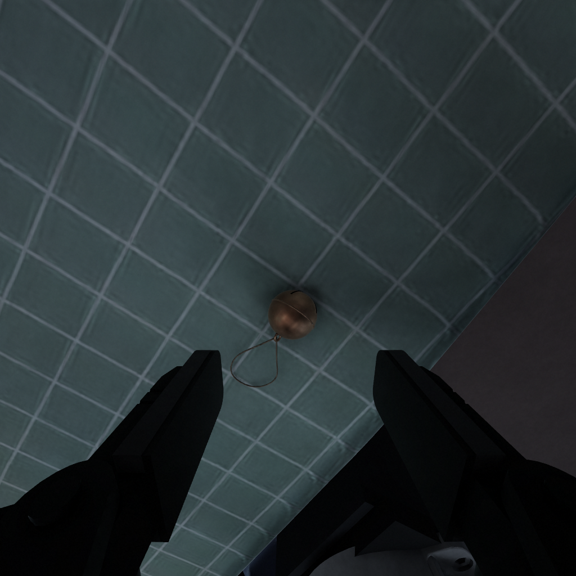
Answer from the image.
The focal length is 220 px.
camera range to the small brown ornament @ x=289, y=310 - 110 mm
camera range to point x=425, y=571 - 164 mm
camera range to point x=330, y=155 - 114 mm
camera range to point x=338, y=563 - 178 mm
